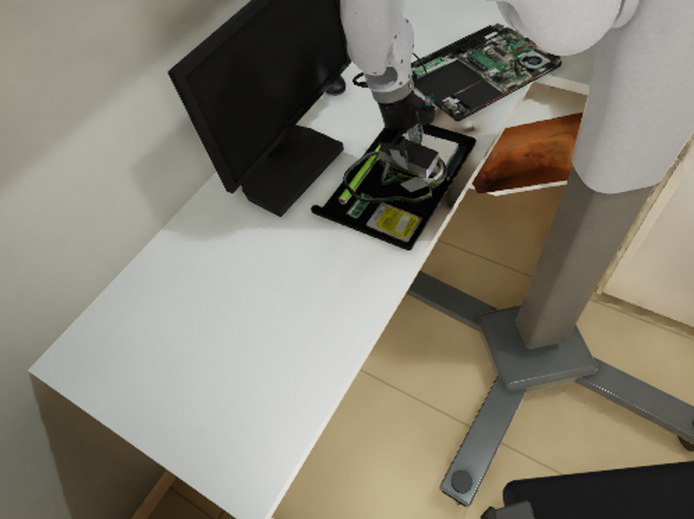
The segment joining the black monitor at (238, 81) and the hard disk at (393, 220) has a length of 0.40 m.
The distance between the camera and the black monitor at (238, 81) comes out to 0.90 m.
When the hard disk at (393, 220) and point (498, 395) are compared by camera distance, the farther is point (498, 395).
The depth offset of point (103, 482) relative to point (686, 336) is -0.40 m.
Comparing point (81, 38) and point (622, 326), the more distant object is point (622, 326).
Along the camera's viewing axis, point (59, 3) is 0.76 m out.
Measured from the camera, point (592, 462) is 1.49 m away.
